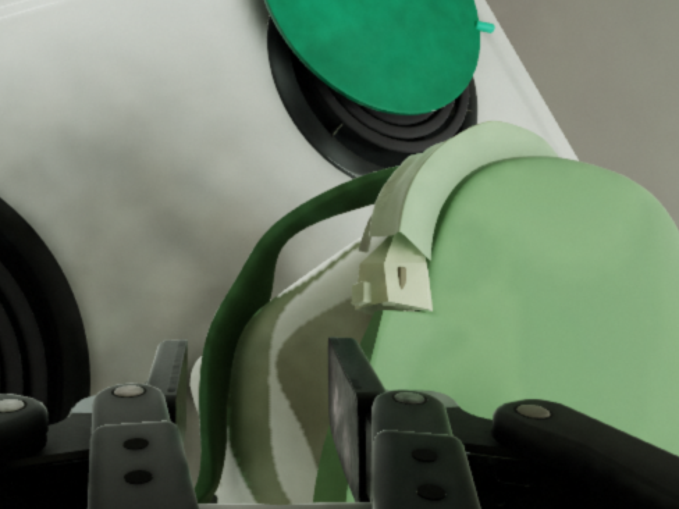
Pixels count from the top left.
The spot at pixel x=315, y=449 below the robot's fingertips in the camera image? Yes.
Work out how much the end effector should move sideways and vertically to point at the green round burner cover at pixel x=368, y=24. 8.8cm to the right, 13.1cm up.
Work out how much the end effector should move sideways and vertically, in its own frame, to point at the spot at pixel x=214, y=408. 1.7cm to the left, 7.4cm down.
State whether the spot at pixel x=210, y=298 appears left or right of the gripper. Left.
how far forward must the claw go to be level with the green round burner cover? 37.4cm.
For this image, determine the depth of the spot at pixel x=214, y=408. 34.2cm.
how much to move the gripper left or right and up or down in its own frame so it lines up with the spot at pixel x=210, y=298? 2.2cm to the left, 4.5cm down.
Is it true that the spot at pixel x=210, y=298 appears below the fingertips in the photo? No.
